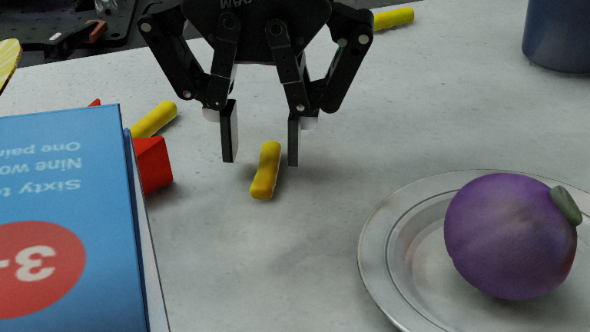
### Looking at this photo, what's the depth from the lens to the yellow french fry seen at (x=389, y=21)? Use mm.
683 millimeters

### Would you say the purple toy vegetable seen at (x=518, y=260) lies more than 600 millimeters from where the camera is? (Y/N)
N

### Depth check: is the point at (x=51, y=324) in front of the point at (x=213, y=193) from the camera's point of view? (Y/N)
Y

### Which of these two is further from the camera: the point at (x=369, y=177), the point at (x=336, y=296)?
the point at (x=369, y=177)

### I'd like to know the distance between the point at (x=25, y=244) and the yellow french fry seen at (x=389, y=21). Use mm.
527 millimeters

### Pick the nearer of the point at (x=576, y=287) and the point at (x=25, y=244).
the point at (x=25, y=244)

